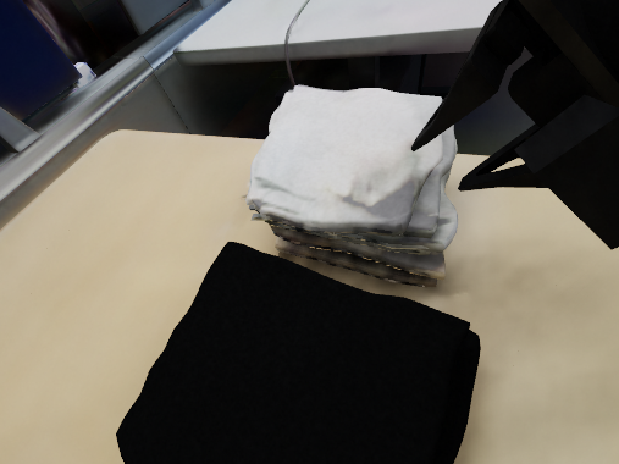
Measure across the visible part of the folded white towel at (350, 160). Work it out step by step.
Real size ≈ 15.9 cm
Endpoints: (255, 155), (436, 165)
Size in pixels = √((436 - 255)² + (165 - 155)²) = 181 px
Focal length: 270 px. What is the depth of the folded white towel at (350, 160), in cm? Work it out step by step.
Distance = focal length · real size / size in pixels = 270 · 15.9 / 181 = 23.7 cm
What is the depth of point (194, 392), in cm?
15.7
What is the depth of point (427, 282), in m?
0.25
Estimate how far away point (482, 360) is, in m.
0.21
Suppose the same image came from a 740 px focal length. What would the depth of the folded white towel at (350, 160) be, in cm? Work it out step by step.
Distance = focal length · real size / size in pixels = 740 · 15.9 / 181 = 65.0 cm
